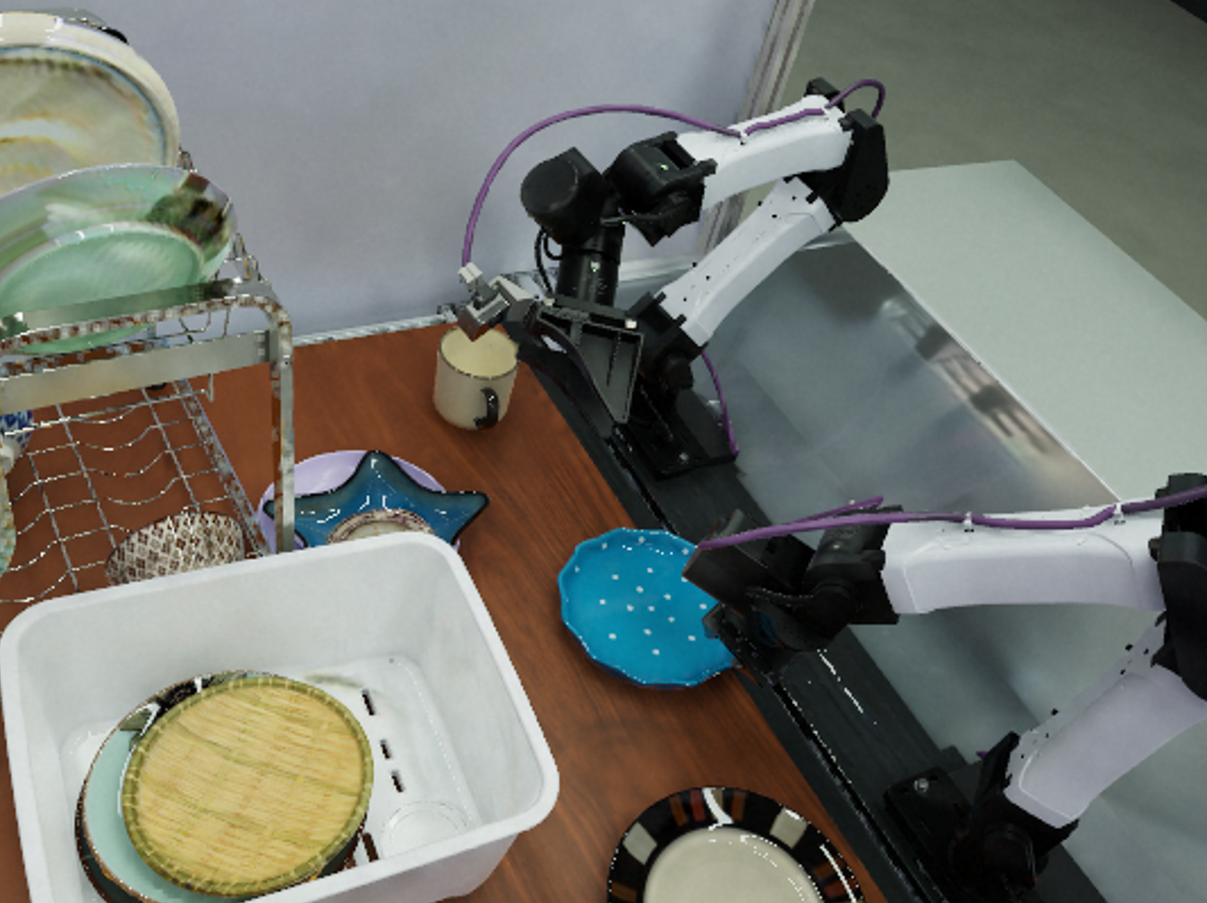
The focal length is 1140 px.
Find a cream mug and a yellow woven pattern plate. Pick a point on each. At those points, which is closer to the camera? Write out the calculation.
Cream mug: at (467, 392), depth ≈ 124.1 cm
Yellow woven pattern plate: at (286, 813), depth ≈ 83.9 cm
Depths: 83.9 < 124.1
Closer: yellow woven pattern plate
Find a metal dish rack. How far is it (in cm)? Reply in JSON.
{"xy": [130, 365], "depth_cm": 74.5}
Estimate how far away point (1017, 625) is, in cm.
123.8
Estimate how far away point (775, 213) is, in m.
1.194
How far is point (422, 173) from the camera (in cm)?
132.1
